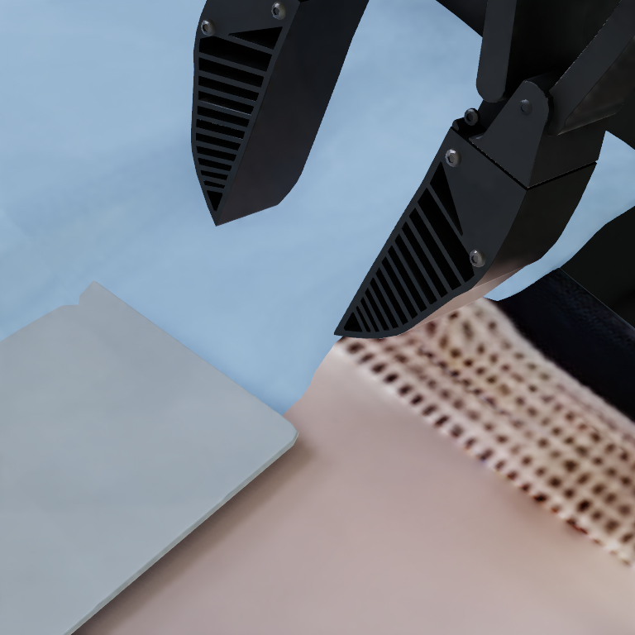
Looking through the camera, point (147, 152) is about 22.1 inches away.
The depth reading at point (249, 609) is 19.2 inches.
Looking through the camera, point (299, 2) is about 18.3 inches away.
